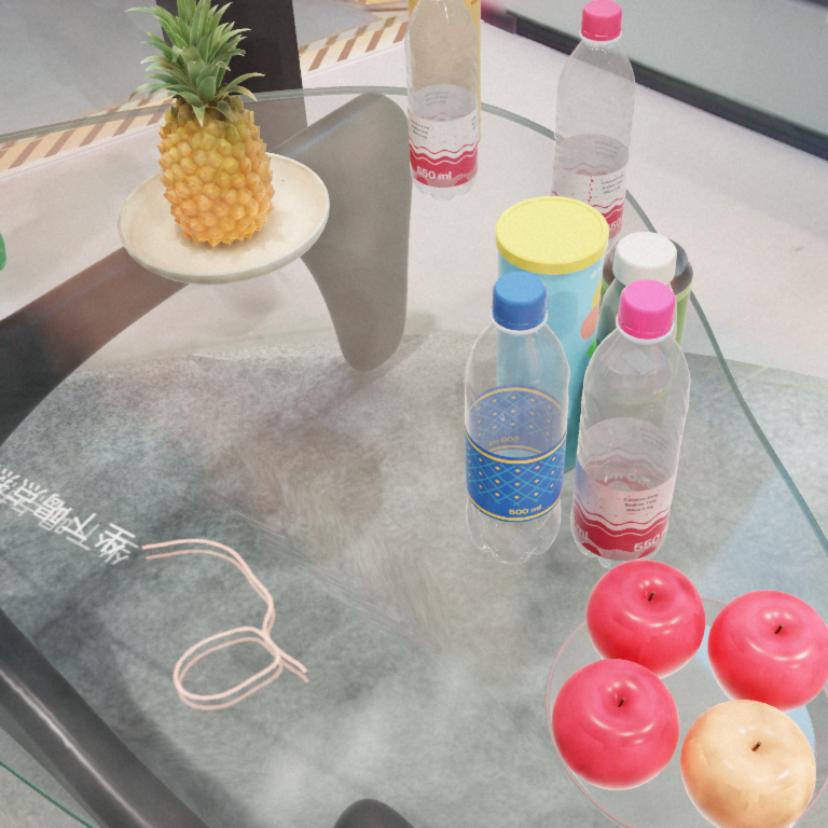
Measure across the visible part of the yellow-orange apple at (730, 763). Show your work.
Real span ≈ 6.9 cm
Edge pixels: (680, 763), (814, 763)
Span in the image = 814 - 680 = 134 px
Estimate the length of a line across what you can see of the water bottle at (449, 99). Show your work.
Real span ≈ 6.2 cm
Edge pixels: (407, 100), (477, 99)
Span in the image = √((477 - 407)² + (100 - 99)²) = 70 px
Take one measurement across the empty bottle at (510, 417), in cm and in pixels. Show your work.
Real span ≈ 6.2 cm
Edge pixels: (464, 417), (566, 417)
Span in the image = 566 - 464 = 102 px
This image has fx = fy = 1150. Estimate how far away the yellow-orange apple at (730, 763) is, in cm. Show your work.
Distance = focal length × real span / span in the image = 1150 × 6.9 / 134 = 59.2 cm
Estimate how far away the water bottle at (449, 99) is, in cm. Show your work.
Distance = focal length × real span / span in the image = 1150 × 6.2 / 70 = 101.9 cm
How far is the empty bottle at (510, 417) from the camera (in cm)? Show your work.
Distance = focal length × real span / span in the image = 1150 × 6.2 / 102 = 69.9 cm
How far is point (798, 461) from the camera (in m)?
1.360
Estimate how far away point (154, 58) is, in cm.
93.7
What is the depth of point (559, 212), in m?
0.735
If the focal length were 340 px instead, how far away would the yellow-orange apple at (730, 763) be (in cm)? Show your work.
Distance = focal length × real span / span in the image = 340 × 6.9 / 134 = 17.5 cm
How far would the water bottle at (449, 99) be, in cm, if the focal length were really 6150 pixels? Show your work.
Distance = focal length × real span / span in the image = 6150 × 6.2 / 70 = 544.7 cm
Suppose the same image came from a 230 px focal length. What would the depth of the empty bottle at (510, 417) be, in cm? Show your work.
Distance = focal length × real span / span in the image = 230 × 6.2 / 102 = 14.0 cm
